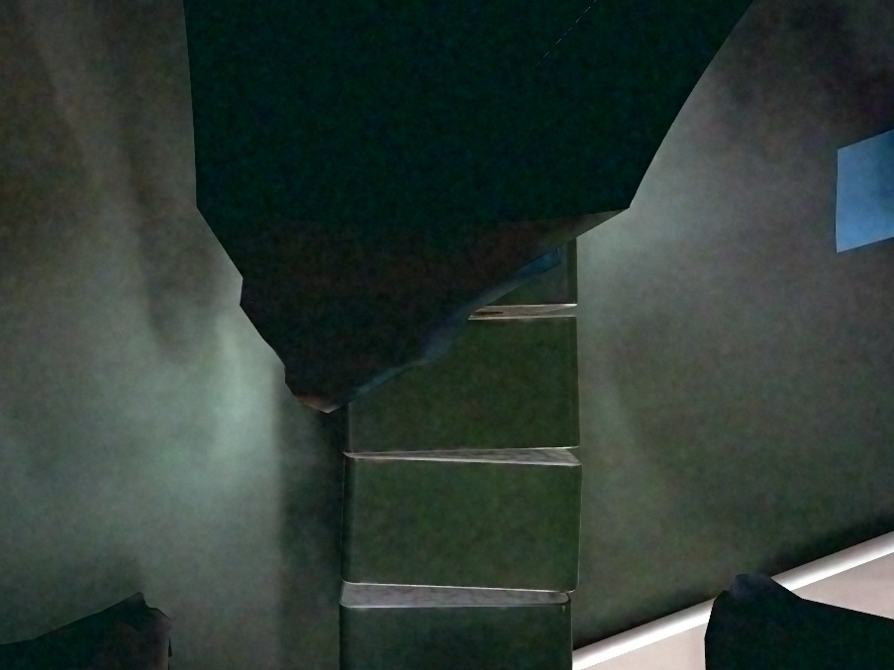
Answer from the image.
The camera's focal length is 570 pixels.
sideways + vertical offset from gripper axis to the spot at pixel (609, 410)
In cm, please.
3.9 centimetres to the right, then 1.8 centimetres up

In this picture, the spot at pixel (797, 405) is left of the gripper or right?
right

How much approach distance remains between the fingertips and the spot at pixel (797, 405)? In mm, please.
around 53 millimetres

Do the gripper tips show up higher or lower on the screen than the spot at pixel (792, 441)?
lower

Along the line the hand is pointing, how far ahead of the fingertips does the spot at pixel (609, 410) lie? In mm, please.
around 53 millimetres

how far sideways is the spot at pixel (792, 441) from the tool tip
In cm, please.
7.9 centimetres to the right

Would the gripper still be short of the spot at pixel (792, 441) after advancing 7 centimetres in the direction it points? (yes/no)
no

